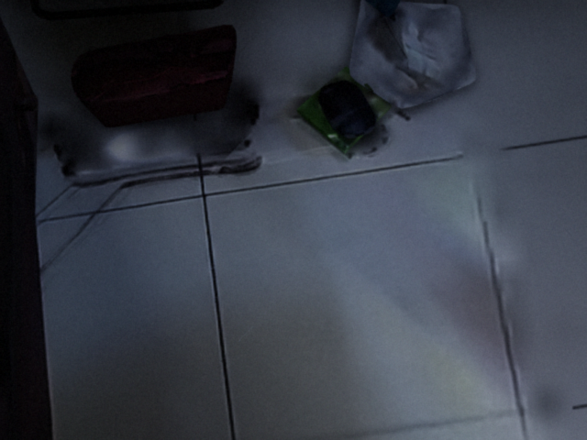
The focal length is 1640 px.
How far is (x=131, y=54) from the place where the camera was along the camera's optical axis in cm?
238.4

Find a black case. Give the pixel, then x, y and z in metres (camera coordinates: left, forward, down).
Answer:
(352, 122), at (-0.086, 2.393, -0.142)

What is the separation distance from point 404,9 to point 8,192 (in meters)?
0.665

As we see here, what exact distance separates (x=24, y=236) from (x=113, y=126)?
0.235 meters

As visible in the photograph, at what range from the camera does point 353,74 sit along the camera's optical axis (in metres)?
2.443

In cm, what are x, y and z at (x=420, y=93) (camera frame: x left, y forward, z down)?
(-18.8, 243.1, -18.7)

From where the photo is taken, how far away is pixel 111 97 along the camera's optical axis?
7.757 ft

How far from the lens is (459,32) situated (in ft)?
8.094

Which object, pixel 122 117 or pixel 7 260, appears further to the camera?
pixel 122 117

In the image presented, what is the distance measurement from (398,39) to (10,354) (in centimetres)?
75.0

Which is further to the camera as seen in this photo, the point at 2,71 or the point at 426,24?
the point at 426,24

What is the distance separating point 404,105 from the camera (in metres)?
2.413

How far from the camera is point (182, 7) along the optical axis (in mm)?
2516

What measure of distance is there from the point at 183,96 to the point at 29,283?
0.350 metres

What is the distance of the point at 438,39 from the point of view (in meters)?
2.454

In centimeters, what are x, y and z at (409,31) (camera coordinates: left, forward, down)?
(-17.4, 246.0, -28.3)

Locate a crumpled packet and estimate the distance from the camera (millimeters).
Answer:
(412, 59), 2461 millimeters

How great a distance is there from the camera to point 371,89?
243.4 cm

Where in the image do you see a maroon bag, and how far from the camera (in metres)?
(147, 73), 2.373 metres

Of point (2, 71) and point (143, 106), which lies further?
point (143, 106)
